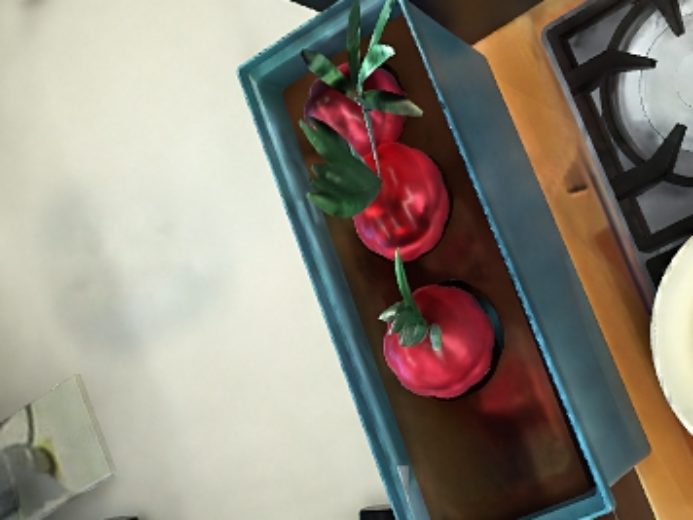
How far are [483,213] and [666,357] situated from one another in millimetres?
110

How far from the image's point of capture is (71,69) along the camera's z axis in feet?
5.62

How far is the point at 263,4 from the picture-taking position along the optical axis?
1518 millimetres

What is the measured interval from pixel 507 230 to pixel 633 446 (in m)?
0.12

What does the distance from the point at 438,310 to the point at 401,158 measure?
0.07m

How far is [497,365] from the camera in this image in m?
0.54

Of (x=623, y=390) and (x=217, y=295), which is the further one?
(x=217, y=295)

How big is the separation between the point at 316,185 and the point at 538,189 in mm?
178

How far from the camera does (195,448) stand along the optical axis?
61.85 inches

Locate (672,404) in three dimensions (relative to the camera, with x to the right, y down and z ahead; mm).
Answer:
(149, 66, 532)

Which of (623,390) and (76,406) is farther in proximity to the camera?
(76,406)

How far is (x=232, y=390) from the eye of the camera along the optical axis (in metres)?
1.54

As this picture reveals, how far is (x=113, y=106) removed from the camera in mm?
1665

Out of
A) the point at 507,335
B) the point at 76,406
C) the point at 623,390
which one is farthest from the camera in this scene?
the point at 76,406

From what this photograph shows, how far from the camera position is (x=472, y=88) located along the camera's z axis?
1.927 ft

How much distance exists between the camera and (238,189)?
153.7 cm

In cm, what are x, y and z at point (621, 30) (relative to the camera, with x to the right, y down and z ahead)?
(14.7, -12.2, 61.9)
